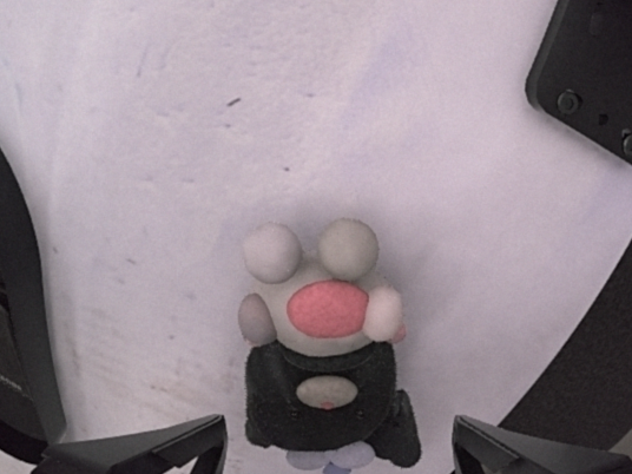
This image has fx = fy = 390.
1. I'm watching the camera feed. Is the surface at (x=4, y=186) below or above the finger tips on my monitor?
The surface at (x=4, y=186) appears above the finger tips in the image.
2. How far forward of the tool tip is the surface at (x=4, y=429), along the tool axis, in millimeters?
77 mm from the fingertips.
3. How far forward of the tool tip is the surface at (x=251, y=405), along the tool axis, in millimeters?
10 mm from the fingertips.
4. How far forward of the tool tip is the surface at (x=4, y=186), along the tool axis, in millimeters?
6 mm from the fingertips.
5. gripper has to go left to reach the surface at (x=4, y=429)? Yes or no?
yes
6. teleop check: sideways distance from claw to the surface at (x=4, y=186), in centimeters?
I'd say 16.2 cm to the left.
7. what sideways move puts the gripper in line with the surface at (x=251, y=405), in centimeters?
Should be 3.6 cm to the left.
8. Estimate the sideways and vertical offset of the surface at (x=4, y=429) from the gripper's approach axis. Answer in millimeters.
Move 314 mm to the left and 119 mm down.
